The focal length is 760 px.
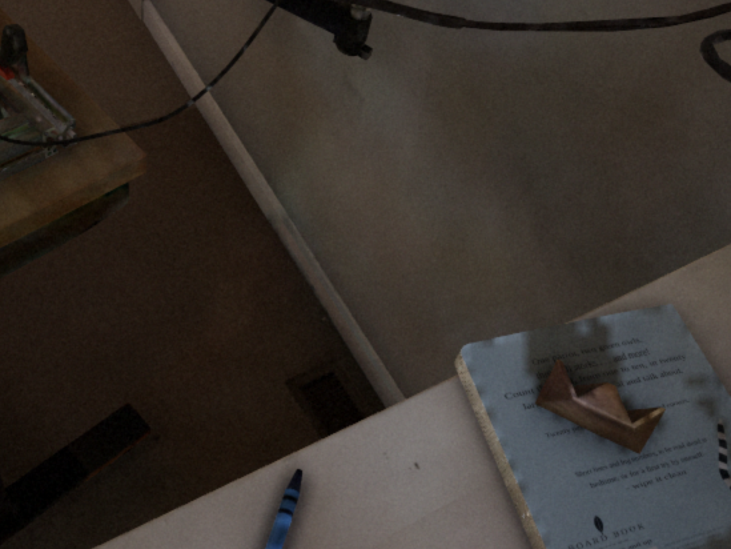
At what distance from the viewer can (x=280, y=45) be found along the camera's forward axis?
1583 millimetres

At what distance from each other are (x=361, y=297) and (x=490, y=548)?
1228 millimetres

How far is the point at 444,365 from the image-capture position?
143.2 centimetres

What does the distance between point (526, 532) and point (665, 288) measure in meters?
0.217

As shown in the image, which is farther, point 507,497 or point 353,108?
point 353,108

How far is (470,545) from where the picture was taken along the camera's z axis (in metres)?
0.399

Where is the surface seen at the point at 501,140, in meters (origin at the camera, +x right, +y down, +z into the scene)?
(0.197, -0.195, 1.117)

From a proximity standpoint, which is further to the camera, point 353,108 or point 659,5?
point 353,108

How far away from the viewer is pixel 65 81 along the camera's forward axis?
2.769 feet

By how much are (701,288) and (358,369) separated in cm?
119.1

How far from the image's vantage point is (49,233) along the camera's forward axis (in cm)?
78.1

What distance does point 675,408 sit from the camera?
45.8cm

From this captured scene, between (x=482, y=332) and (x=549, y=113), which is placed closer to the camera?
(x=549, y=113)

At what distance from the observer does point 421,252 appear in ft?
4.527

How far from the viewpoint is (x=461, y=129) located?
3.884 ft

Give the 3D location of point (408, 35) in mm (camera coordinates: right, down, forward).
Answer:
(68, -381, 1222)

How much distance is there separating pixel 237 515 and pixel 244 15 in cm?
148.1
